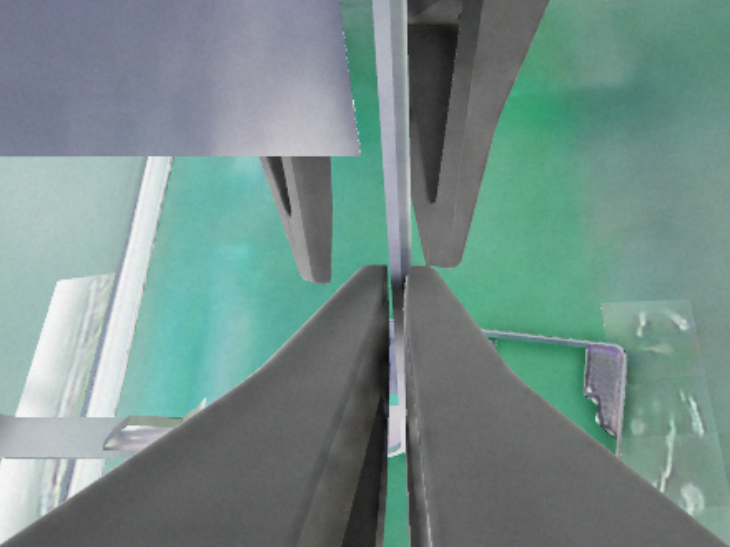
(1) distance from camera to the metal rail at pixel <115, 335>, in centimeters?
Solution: 50.2 cm
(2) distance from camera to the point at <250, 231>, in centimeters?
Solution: 52.1 cm
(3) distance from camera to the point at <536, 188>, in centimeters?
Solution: 48.3 cm
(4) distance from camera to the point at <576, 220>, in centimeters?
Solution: 46.4 cm
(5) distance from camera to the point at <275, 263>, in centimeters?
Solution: 50.2 cm
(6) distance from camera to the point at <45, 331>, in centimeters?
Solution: 51.8 cm
